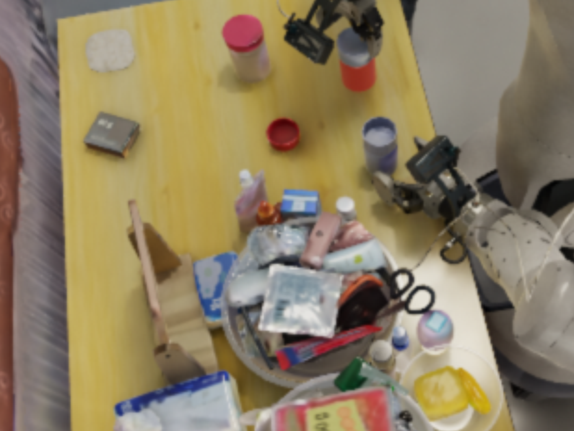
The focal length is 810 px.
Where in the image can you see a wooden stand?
[173, 309]

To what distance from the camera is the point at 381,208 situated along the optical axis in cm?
124.5

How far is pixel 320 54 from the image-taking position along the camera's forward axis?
114.7 centimetres

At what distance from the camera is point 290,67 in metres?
1.394

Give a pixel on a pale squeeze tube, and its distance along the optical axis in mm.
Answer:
(372, 253), 1129 mm

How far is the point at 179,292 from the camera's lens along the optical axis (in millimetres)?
1218

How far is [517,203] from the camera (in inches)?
49.51

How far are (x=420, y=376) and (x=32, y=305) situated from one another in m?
0.866

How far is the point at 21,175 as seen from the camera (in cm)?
174.2

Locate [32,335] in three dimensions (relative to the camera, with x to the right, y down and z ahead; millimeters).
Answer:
(-476, 229, 1596)

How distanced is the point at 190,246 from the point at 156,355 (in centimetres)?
26.1

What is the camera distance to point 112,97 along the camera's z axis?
1.415 m

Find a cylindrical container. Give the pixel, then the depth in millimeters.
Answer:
(385, 138), 1221 millimeters

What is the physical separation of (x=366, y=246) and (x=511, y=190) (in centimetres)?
28.3

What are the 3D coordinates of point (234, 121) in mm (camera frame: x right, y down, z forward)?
(-82, -153, 1358)

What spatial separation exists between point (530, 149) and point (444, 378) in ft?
1.168

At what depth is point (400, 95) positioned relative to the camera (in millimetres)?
1338
